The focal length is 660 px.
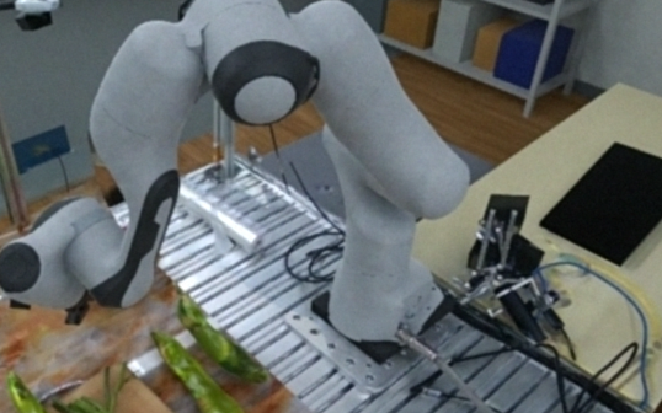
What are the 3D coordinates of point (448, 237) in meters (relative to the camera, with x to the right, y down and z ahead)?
(0.257, 0.070, 1.506)

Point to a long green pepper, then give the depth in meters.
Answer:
[218,411], 0.994 meters

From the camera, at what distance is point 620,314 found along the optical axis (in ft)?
4.438

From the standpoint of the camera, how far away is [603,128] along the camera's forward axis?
1.971 meters

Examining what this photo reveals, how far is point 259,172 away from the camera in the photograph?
1.627 metres

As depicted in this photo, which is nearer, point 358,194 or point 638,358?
point 358,194

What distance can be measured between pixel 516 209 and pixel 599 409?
430 mm

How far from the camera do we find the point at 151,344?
1138 millimetres

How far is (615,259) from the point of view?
146.6cm

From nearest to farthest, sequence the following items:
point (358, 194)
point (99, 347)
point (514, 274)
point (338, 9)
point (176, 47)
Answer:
point (176, 47) < point (338, 9) < point (358, 194) < point (99, 347) < point (514, 274)

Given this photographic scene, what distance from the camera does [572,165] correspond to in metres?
1.796

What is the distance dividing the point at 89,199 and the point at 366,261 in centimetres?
43.8

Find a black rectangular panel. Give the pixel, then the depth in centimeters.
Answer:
(612, 205), 162.0 centimeters

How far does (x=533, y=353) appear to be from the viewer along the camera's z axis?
3.930ft

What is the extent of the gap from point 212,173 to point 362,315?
618mm

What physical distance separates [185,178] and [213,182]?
7.2 cm

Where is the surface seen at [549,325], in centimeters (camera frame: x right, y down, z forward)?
(41.3, 22.8, 131.1)

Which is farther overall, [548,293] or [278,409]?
[548,293]

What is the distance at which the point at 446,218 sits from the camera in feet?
5.134

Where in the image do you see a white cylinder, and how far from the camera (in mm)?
[214, 218], 1393 mm
